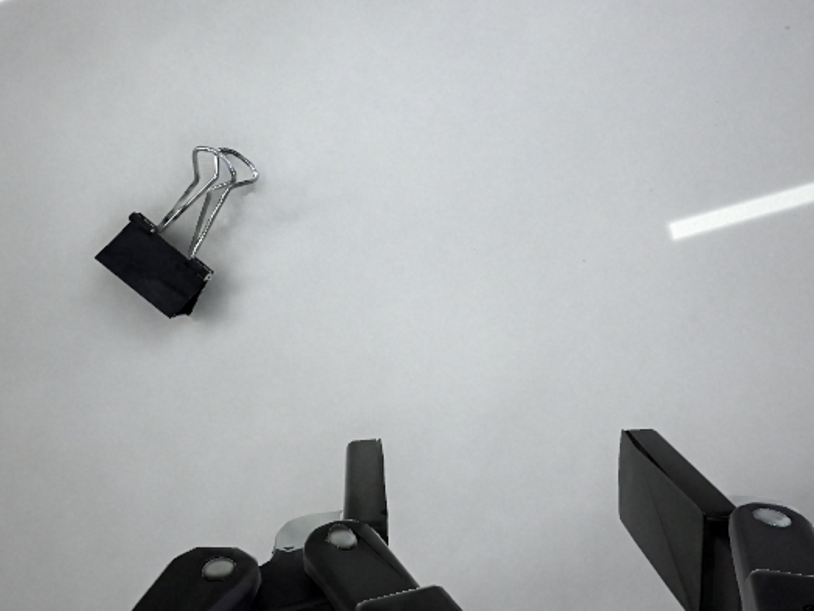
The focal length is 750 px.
L/R offset to the black binder clip from the tips? Answer: left 0.101 m
the depth at the black binder clip? Answer: 0.241 m
The spot at pixel 514,300: lateral and vertical shift needed to align the TCP? Answer: right 0.020 m; up 0.020 m
What is the depth gap between the gripper fingertips and the spot at pixel 514,300, along the approach direction only? Answer: 0.076 m
